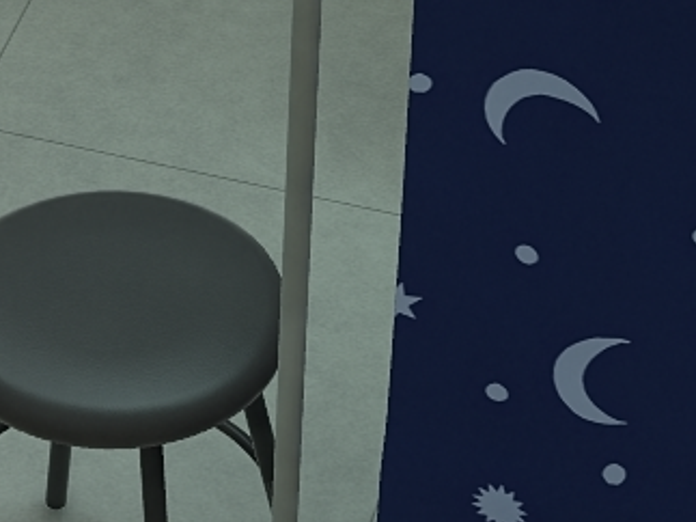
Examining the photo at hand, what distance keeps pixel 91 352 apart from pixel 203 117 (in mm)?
1003

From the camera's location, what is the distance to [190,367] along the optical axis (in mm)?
3612

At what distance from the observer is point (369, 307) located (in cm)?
436.5

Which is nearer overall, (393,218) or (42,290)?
(42,290)

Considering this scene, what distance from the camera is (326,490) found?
4.156m

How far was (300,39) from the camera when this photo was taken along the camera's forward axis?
2748 millimetres

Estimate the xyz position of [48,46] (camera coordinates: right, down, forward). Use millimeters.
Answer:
(-345, -247, 4671)

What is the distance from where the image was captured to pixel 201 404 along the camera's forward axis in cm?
358.9

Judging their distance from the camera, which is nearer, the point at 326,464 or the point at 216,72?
the point at 326,464

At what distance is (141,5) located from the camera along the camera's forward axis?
4.734m

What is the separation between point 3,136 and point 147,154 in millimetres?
164

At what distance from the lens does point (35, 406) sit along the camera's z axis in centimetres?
357.7

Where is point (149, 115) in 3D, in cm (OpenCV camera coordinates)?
(-22.5, -16.5, 458.7)

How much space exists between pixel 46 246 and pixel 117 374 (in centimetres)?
18.0

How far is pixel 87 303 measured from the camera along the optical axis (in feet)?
12.029

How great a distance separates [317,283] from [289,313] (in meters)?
1.472

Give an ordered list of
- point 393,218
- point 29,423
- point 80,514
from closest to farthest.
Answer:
1. point 29,423
2. point 80,514
3. point 393,218

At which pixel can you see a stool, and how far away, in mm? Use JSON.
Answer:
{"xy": [156, 367], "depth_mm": 3609}
